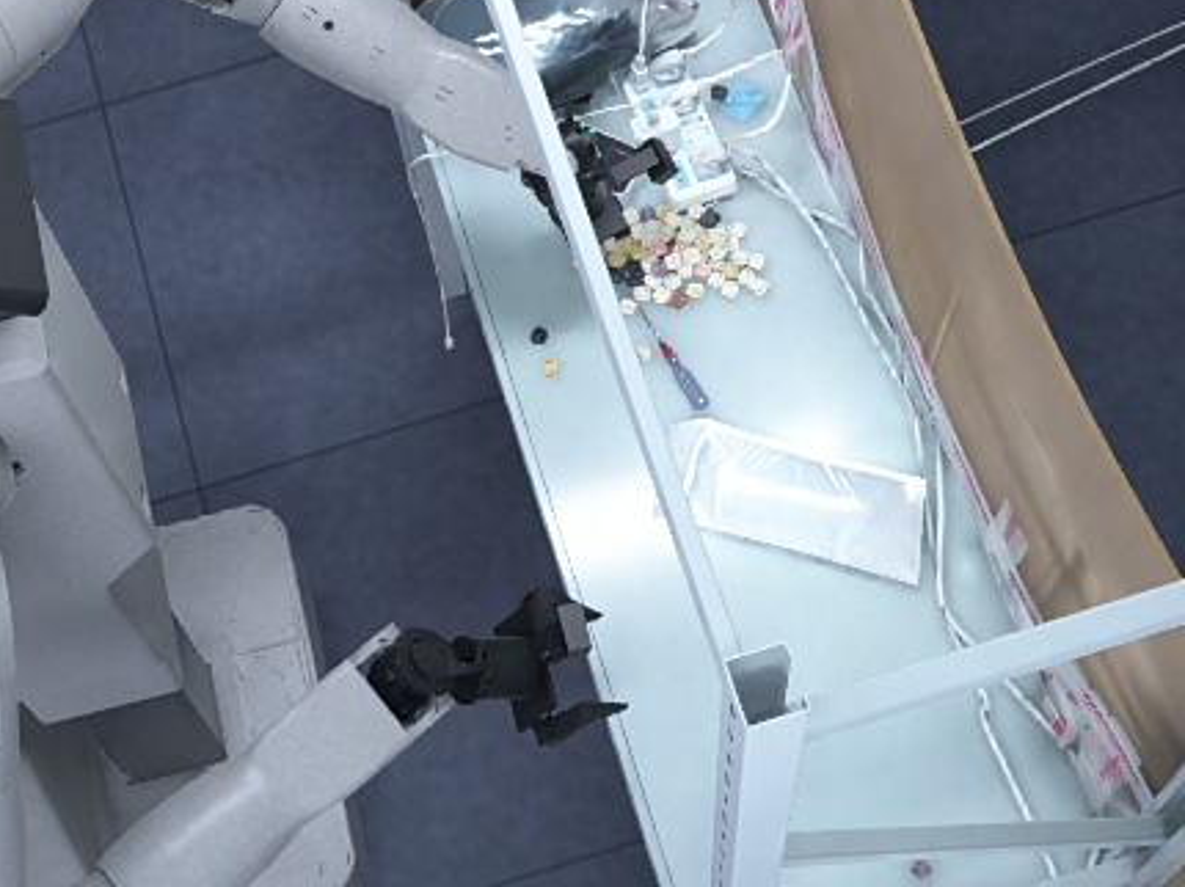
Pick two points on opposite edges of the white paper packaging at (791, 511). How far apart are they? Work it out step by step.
Physical size ≈ 10.1 cm
Endpoints: (782, 545), (807, 452)
Size in pixels = √((807 − 782)² + (545 − 452)²) = 96 px
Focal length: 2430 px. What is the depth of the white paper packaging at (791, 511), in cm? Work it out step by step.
Depth = focal length × physical size ÷ size in pixels = 2430 × 10.1 ÷ 96 = 255.7 cm
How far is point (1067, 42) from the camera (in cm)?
355.7
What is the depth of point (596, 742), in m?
3.15
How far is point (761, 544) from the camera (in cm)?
244.6
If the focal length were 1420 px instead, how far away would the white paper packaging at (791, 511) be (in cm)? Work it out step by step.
Depth = focal length × physical size ÷ size in pixels = 1420 × 10.1 ÷ 96 = 149.4 cm
